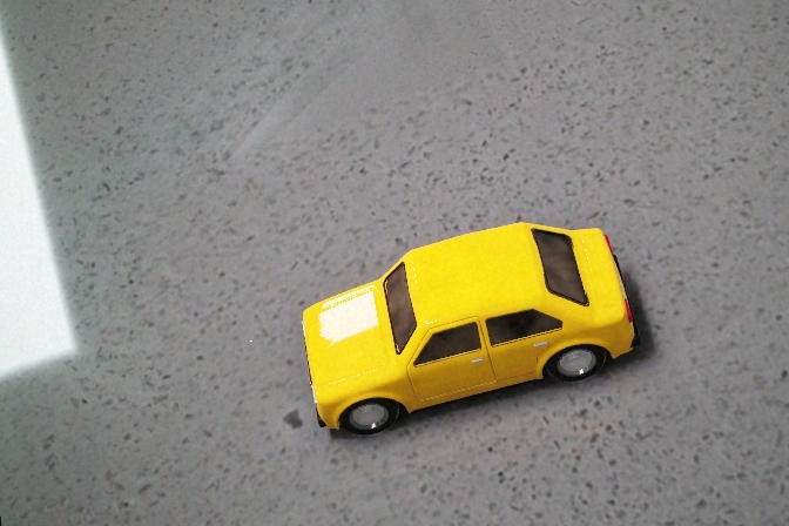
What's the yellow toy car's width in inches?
About 2.0 in
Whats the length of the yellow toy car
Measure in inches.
About 4.1 in
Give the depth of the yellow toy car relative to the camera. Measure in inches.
About 27.7 in
